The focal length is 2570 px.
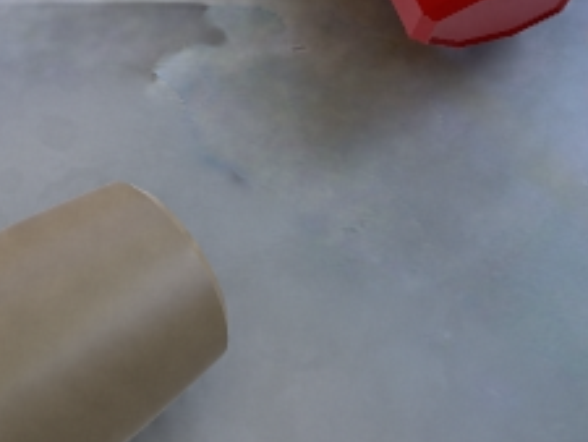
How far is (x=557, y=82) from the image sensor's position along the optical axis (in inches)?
27.86

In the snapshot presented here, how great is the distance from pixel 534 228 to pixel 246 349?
85mm

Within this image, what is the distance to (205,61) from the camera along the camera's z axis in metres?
0.701

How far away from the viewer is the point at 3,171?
0.683 metres

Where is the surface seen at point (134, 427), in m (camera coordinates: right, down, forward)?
(-0.039, 0.050, 0.623)

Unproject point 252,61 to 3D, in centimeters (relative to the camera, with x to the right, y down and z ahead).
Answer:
(-1.1, -4.3, 70.2)

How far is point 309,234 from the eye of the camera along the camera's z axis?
2.241ft

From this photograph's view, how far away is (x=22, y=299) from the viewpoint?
602 mm

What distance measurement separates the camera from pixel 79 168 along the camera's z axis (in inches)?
26.96

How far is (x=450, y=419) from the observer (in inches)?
26.21

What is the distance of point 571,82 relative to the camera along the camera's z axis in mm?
708

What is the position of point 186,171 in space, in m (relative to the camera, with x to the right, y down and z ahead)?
(-0.029, -0.013, 0.687)

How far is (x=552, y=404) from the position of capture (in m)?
0.670
